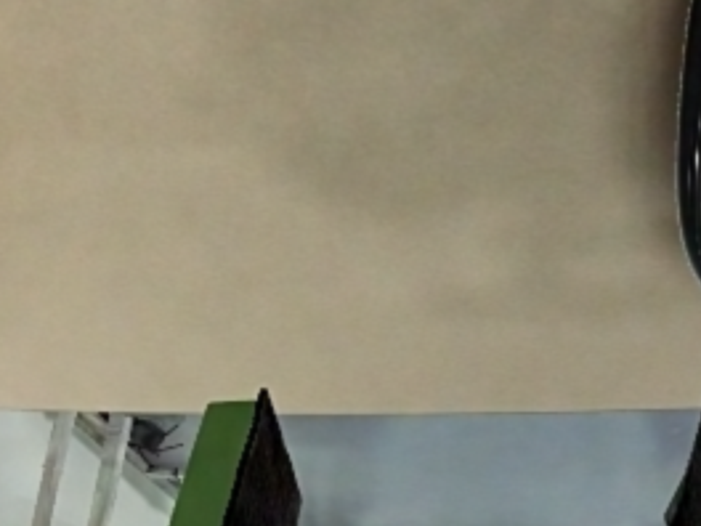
**Question:** Guess how far the spot at pixel (378, 134) is from the lens.
**Answer:** Roughly 17.8 cm.

**Question:** Guess how far the spot at pixel (651, 235) is from the lens.
**Answer:** Roughly 19.4 cm.

**Question:** Guess how far the spot at pixel (349, 266) is from the lens.
**Answer:** Roughly 22.3 cm.

**Question:** Guess how far the spot at pixel (338, 256) is from the lens.
**Answer:** Roughly 22.0 cm.

**Question:** Guess how far the spot at pixel (426, 144) is from the lens.
**Answer:** Roughly 17.9 cm.

**Question:** Guess how far the spot at pixel (264, 224) is from the lens.
**Answer:** Roughly 21.1 cm.

**Question:** How far apart, point to point, are the spot at pixel (264, 224) and the spot at pixel (338, 256)?
**Answer:** Roughly 2.5 cm.

